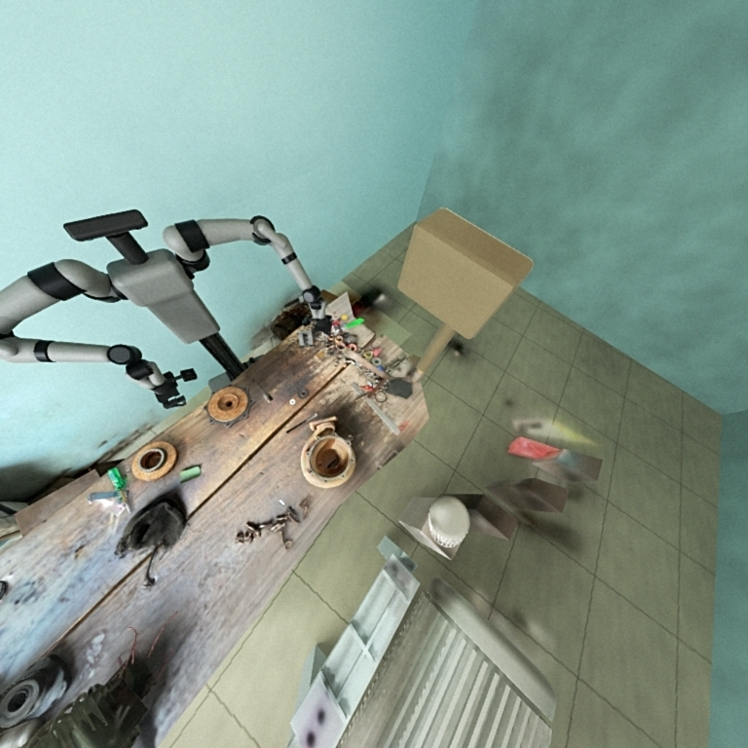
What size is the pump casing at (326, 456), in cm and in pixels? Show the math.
True span ≈ 26.2 cm
Endpoints: (315, 420), (335, 485)
Span in pixels = √((335 − 315)² + (485 − 420)²) = 68 px
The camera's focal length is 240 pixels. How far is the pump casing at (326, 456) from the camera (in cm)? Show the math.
Depth = focal length × true span ÷ span in pixels = 240 × 26.2 ÷ 68 = 92.5 cm
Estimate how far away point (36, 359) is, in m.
0.65
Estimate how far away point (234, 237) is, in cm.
83.4
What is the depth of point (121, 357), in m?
0.72
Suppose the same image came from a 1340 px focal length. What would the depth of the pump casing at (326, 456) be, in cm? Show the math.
Depth = focal length × true span ÷ span in pixels = 1340 × 26.2 ÷ 68 = 516.3 cm
